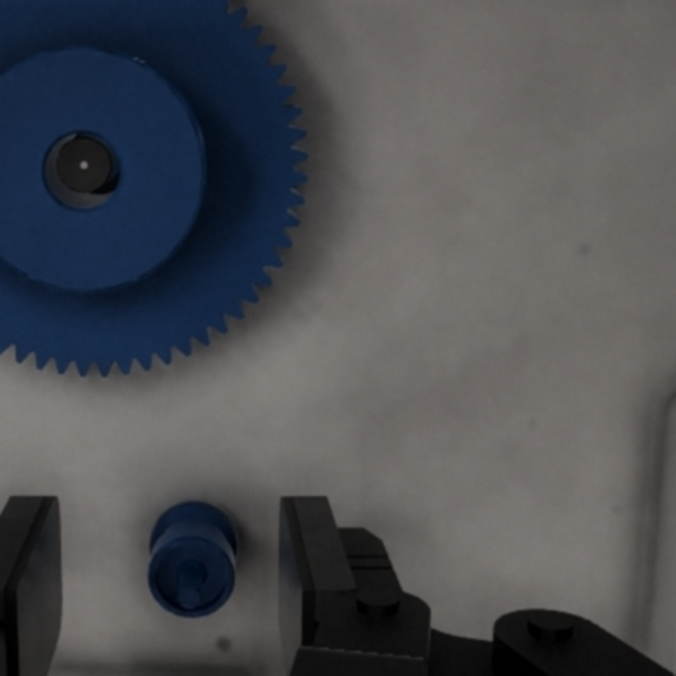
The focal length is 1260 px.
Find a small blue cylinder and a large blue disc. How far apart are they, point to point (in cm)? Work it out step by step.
Small blue cylinder: pixel (201, 575), depth ≈ 18.8 cm
Large blue disc: pixel (166, 291), depth ≈ 18.5 cm
Gap across the image ≈ 4.3 cm
Depth gap = 18.8 - 18.5 = 0.3 cm
Straight-line distance = √(gap across the image² + depth gap²) = √(4.3² + 0.3²) = 4.3 cm
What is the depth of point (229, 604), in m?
0.205
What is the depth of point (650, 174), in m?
0.190
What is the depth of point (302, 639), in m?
0.151
